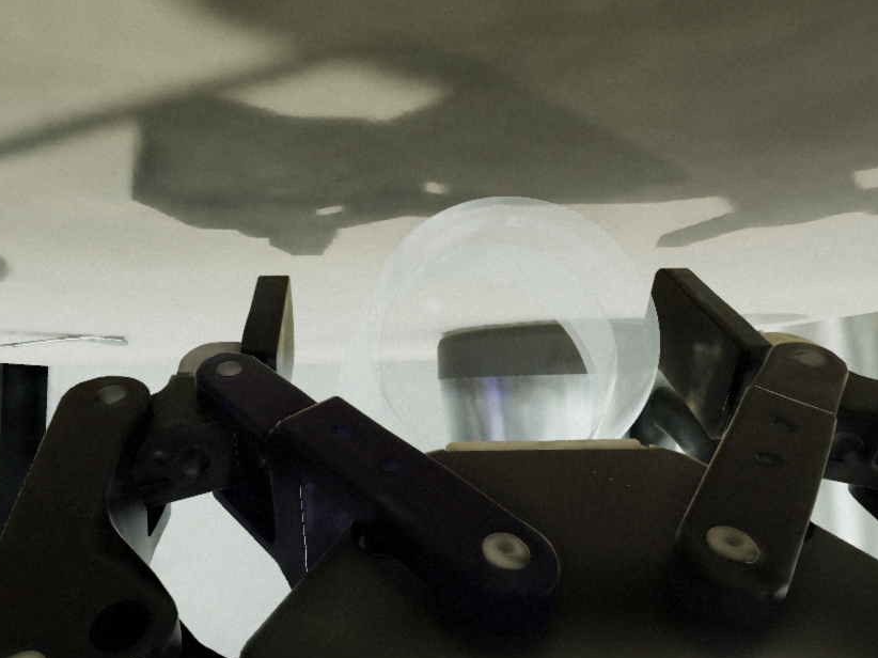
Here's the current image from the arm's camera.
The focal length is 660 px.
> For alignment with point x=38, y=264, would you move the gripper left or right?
Left
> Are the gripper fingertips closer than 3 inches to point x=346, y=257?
Yes
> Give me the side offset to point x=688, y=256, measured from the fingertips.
Right by 6.8 centimetres
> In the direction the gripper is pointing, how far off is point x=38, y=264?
About 0.7 centimetres
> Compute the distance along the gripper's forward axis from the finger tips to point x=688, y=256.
About 1.6 centimetres
